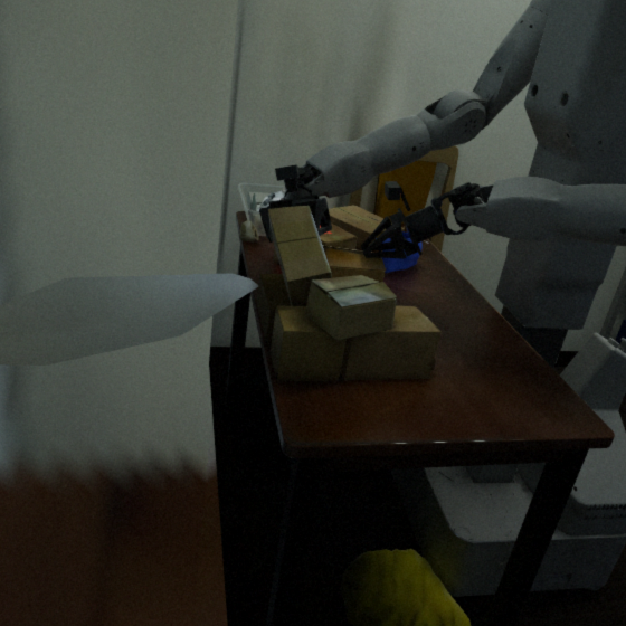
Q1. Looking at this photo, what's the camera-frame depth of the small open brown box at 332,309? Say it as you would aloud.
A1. Ninety centimetres

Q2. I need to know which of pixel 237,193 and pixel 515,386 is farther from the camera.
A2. Pixel 237,193

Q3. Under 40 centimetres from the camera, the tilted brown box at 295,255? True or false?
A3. False

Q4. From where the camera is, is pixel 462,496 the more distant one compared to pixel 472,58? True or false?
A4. False

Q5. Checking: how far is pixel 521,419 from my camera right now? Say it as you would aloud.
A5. Ninety-six centimetres

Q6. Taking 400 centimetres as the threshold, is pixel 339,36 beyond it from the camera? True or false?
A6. False

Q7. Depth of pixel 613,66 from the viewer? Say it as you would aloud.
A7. One hundred six centimetres

